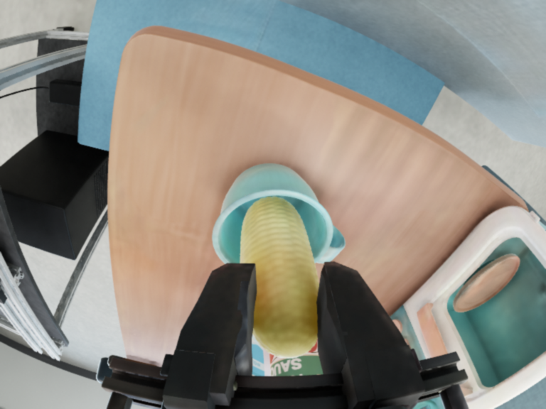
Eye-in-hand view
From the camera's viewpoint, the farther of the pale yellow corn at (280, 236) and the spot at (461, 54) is the spot at (461, 54).
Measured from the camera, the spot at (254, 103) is 13 centimetres away.
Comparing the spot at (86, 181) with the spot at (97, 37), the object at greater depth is the spot at (86, 181).
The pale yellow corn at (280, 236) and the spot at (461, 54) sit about 28 centimetres from each other.
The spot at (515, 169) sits 100 centimetres from the camera.
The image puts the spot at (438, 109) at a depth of 81 centimetres.
